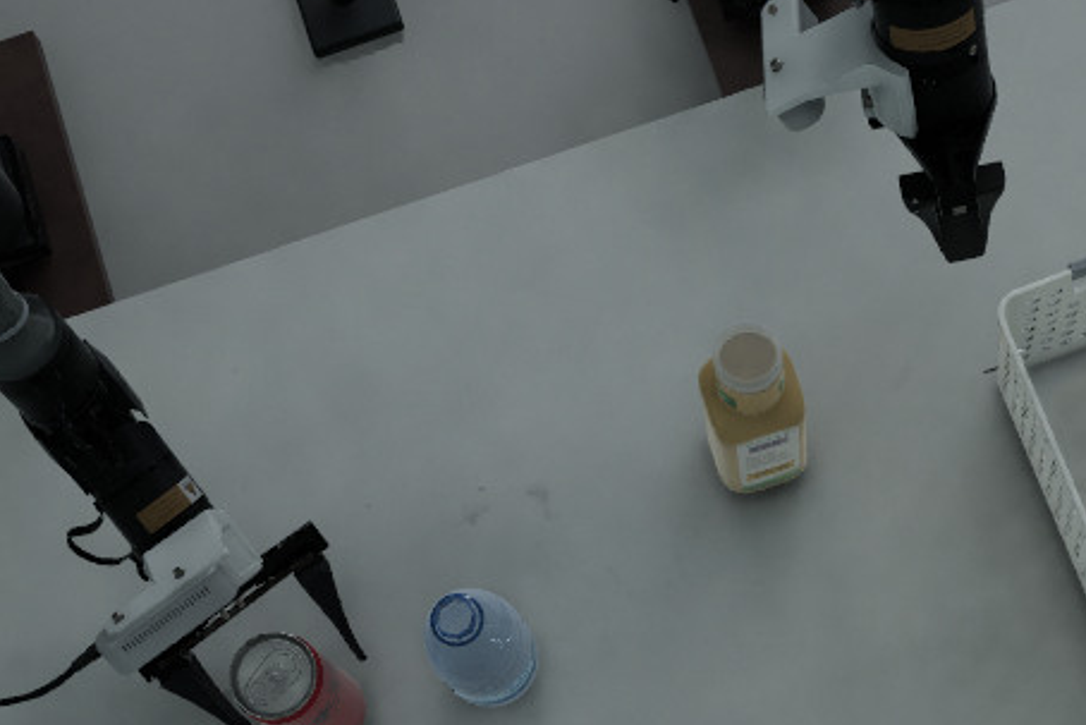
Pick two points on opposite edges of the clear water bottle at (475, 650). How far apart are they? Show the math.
Physical size ≈ 6.3 cm
Edges: (445, 681), (516, 610)
Apparent size = √((516 - 445)² + (681 - 610)²) = 100 px
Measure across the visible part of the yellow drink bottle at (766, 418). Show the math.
Physical size ≈ 6.5 cm
Edges: (706, 429), (806, 411)
Apparent size = √((806 - 706)² + (429 - 411)²) = 102 px
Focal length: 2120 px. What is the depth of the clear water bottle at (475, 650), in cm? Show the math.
Depth = focal length × physical size / apparent size = 2120 × 6.3 / 100 = 133.6 cm
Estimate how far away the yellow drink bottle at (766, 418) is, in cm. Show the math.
Depth = focal length × physical size / apparent size = 2120 × 6.5 / 102 = 135.1 cm
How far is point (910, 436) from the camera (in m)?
1.438
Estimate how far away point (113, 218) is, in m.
1.561
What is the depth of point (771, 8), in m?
1.166
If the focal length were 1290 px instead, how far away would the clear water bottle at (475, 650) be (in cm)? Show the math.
Depth = focal length × physical size / apparent size = 1290 × 6.3 / 100 = 81.3 cm
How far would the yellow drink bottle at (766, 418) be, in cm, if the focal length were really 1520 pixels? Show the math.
Depth = focal length × physical size / apparent size = 1520 × 6.5 / 102 = 96.9 cm
